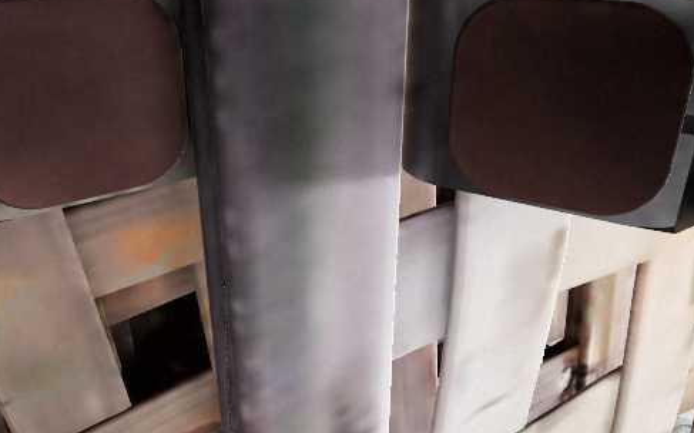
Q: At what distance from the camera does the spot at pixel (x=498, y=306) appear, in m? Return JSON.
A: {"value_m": 0.151}
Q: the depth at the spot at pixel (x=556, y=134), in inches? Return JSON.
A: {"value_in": 3.8}
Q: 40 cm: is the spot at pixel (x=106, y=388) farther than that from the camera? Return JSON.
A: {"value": false}
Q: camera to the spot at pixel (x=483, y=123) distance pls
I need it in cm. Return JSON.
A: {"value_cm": 10.0}
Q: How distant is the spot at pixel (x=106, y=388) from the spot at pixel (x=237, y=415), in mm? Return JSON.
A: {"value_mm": 129}
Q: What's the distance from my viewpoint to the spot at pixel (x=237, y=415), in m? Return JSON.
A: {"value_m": 0.123}
